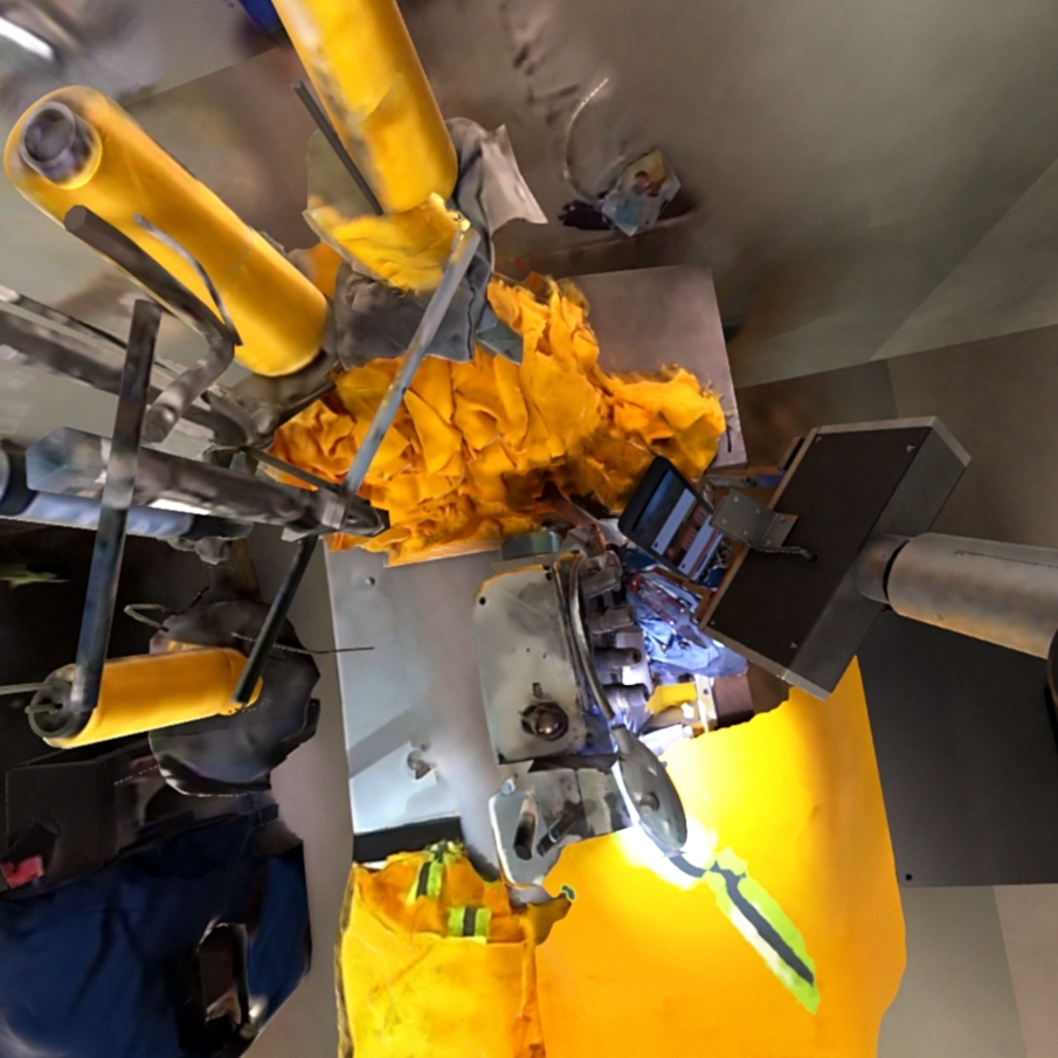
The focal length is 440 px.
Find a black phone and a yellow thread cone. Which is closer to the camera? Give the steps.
Black phone: at (684, 532), depth: about 45.7 cm
Yellow thread cone: at (402, 113), depth: about 29.1 cm
Compare the depths: 29.1 < 45.7
Closer to the camera: yellow thread cone
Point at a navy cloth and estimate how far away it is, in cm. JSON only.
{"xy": [41, 1043], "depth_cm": 88.2}
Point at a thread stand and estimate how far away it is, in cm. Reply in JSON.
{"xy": [191, 409], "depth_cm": 36.0}
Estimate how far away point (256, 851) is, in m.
1.412
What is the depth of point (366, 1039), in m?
0.539
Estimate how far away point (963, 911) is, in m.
1.075
